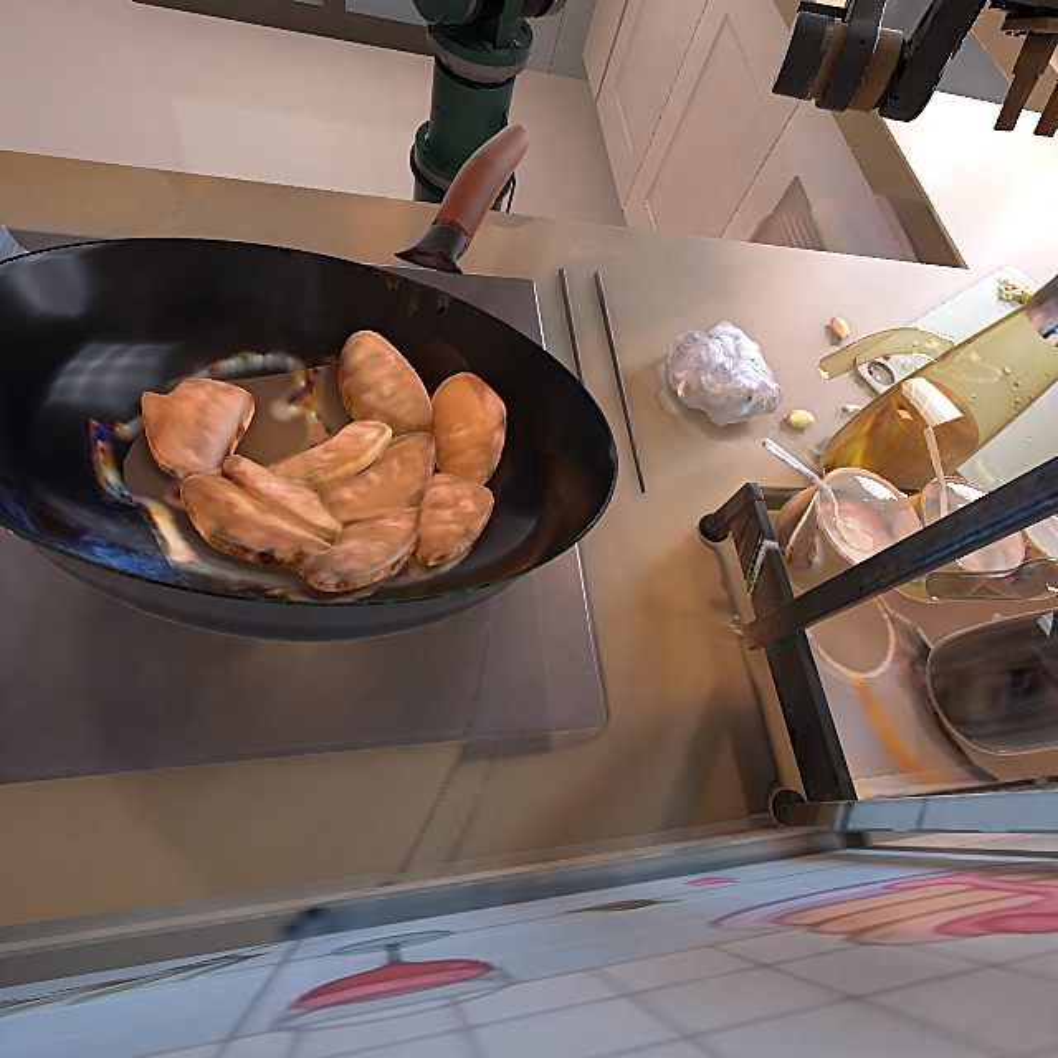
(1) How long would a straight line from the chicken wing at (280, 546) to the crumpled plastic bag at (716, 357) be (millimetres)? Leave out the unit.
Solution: 391
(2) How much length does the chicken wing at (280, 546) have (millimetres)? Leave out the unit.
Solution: 76
